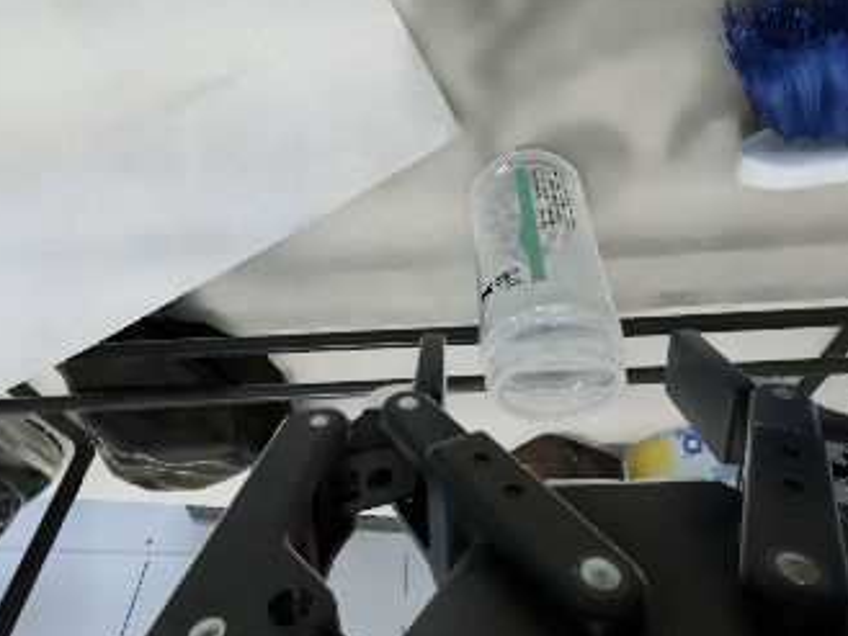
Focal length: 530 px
Question: To get my fingers lined up with the small clear jar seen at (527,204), which way and how far do I move sideways? Reply in plain English.
Answer: 0.4 cm to the left, more or less.

Question: need the TCP aimed at the small clear jar, camera frame up or down? Reply in plain English.
Answer: It has to go up to point at the small clear jar.

Question: how far ahead of the gripper tips is the small clear jar along its axis
Reply in plain English.
Answer: It's 3.9 cm.

